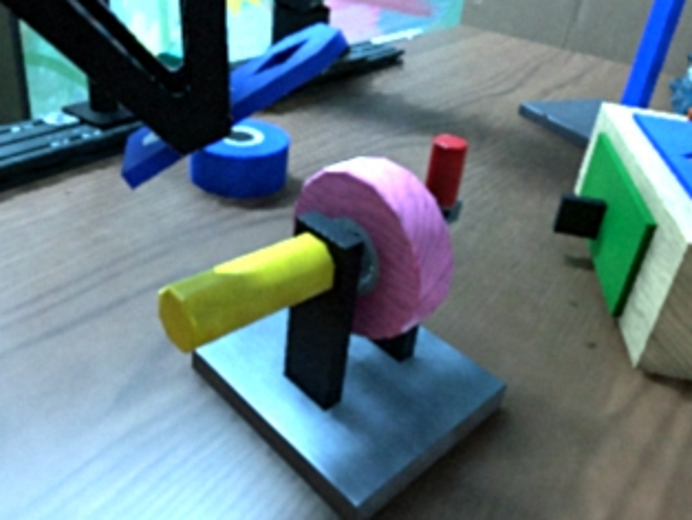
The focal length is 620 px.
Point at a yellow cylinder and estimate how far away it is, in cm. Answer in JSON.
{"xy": [199, 322], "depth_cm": 18.8}
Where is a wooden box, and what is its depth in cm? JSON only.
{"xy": [660, 300], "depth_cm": 31.6}
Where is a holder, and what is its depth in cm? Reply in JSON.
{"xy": [355, 450], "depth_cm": 24.4}
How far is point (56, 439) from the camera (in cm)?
24.7
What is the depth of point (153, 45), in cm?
169.2
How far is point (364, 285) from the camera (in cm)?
24.8
